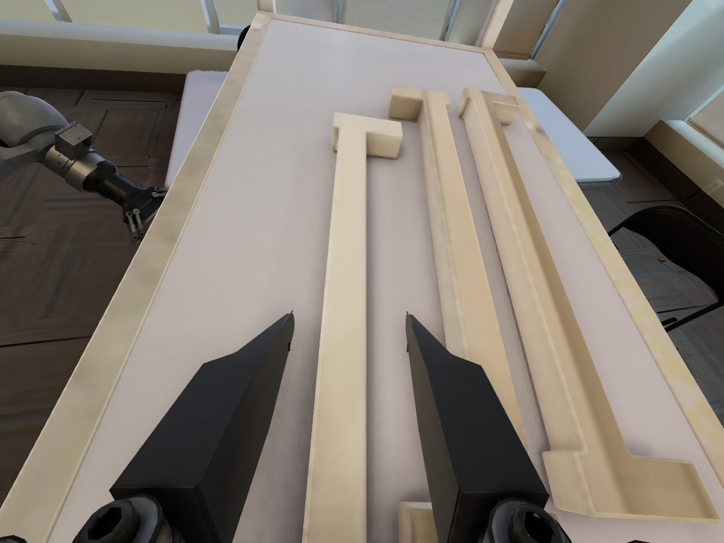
Let me know the depth of the point at x=212, y=228. [centimeters] Reply in plain English.
14.0 centimeters or so.

Give me the depth of the black folding chair at x=705, y=249. [centimeters] Reply in plain English.
Estimated at 109.0 centimeters.

Calculate the distance from the point at x=68, y=410 to the black folding chair at x=705, y=249. [centimeters] Reply in plain English.
172.3 centimeters

How far away from the viewer does the point at x=68, y=410 sit? [centimeters] Reply in plain English.
Looks like 9.3 centimeters.

